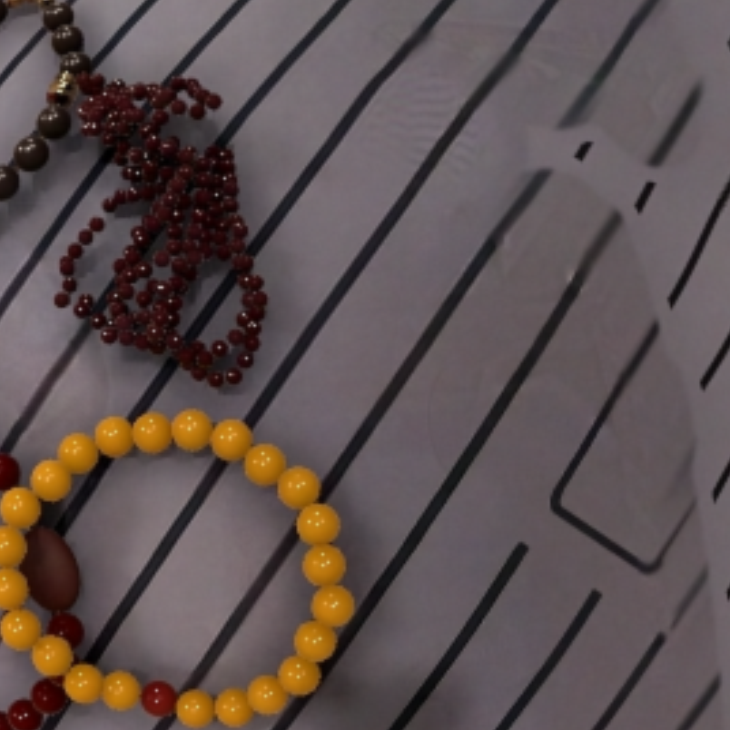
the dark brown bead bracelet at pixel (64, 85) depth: 121 millimeters.
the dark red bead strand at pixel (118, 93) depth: 119 millimeters.
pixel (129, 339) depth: 113 millimeters.
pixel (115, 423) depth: 117 millimeters.
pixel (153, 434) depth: 116 millimeters.
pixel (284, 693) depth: 112 millimeters.
